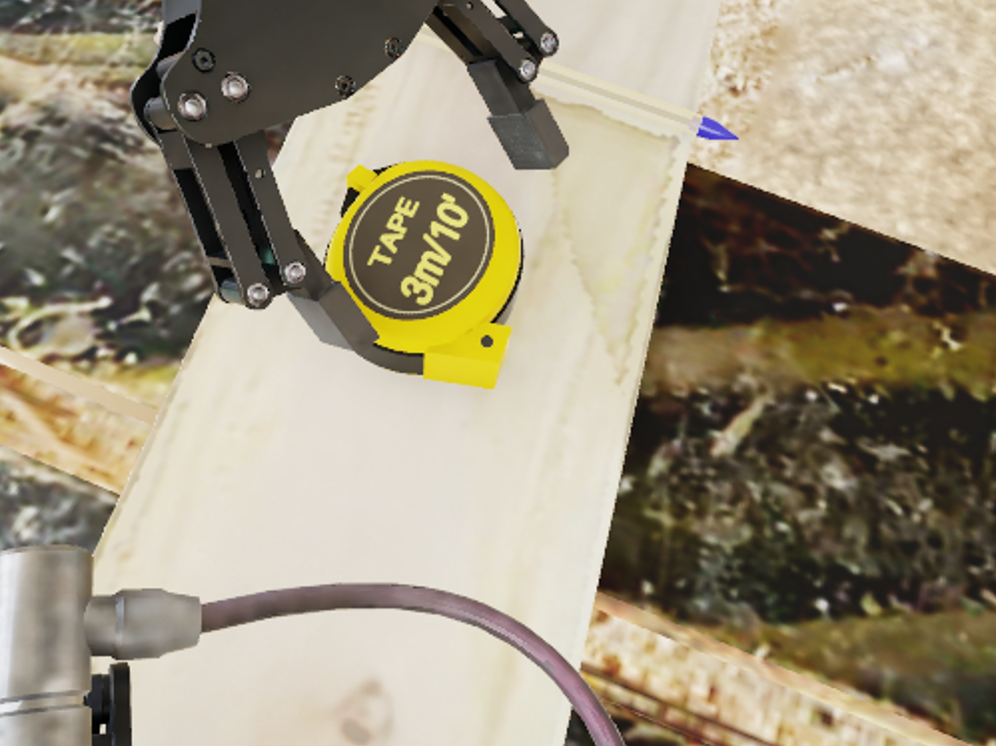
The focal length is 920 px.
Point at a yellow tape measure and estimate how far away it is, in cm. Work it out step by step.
Location: (434, 222)
Edge pixels: (404, 372), (441, 161)
Apparent size = √((441 − 404)² + (372 − 161)²) = 214 px
True size ≈ 6.4 cm
Distance from the camera = focal length × true size / apparent size = 920 × 6.4 / 214 = 27.5 cm
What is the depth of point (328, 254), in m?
0.254
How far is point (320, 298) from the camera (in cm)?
21.6
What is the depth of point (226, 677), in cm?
22.5
